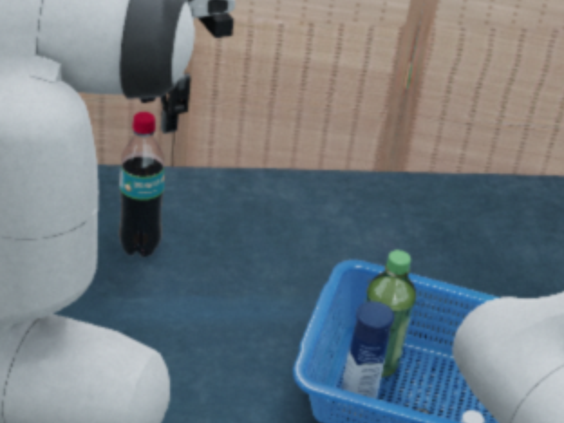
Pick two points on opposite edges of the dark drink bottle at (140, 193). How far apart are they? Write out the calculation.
Physical size ≈ 5.9 cm
Opposite edges: (121, 193), (162, 193)
Size in pixels = 162 - 121 = 41 px
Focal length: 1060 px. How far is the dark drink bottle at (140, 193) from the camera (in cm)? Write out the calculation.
Distance = focal length × physical size / size in pixels = 1060 × 5.9 / 41 = 152.5 cm
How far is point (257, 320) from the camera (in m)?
1.55
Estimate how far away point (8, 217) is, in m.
0.81
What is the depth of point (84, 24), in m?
0.82
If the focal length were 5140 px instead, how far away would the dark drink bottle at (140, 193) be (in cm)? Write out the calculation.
Distance = focal length × physical size / size in pixels = 5140 × 5.9 / 41 = 739.7 cm
